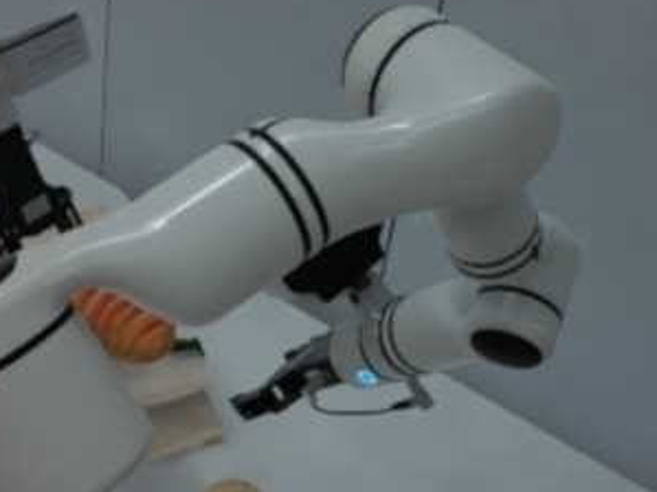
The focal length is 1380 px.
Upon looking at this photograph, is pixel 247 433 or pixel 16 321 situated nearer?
pixel 16 321

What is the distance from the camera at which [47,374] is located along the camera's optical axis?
0.597 metres

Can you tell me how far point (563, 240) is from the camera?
860 millimetres

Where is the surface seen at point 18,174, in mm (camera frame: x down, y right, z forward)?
(-62, -271, 1202)

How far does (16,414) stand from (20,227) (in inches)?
24.71

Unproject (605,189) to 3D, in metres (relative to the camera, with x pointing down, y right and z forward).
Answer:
(-0.051, 0.255, 1.280)

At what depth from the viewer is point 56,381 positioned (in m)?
0.599

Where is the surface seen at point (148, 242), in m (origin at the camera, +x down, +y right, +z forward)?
(-0.001, -0.082, 0.625)

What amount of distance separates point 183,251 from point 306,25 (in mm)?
807

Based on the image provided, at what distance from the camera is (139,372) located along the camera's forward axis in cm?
135.4

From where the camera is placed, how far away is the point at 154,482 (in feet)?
4.317

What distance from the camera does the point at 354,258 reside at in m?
0.963

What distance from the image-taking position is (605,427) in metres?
1.404

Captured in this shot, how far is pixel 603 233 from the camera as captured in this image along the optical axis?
130.3cm

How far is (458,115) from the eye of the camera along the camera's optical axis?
0.653m

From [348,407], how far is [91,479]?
844 millimetres

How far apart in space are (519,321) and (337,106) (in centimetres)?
62.5

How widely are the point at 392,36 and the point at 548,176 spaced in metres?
0.640

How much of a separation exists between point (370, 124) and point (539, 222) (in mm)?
178
